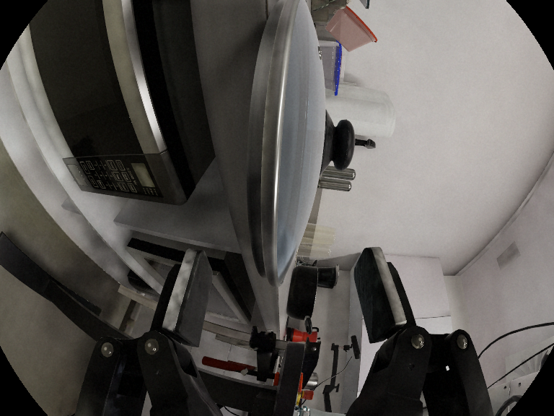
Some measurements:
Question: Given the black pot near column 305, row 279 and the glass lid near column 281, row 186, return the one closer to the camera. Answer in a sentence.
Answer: Between the black pot near column 305, row 279 and the glass lid near column 281, row 186, the one that comes first in depth is the glass lid.

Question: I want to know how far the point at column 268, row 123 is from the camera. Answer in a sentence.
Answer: From where the picture was taken, the point at column 268, row 123 is about 66 millimetres away.

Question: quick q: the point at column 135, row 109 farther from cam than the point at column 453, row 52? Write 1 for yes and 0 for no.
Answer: 0

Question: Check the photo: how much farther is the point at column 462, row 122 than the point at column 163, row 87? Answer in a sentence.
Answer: Compared with the point at column 163, row 87, the point at column 462, row 122 is farther from the lens by 498 millimetres.

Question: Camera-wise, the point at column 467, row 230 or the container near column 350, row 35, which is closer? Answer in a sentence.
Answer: Between the point at column 467, row 230 and the container near column 350, row 35, the one closer to the camera is the container near column 350, row 35.

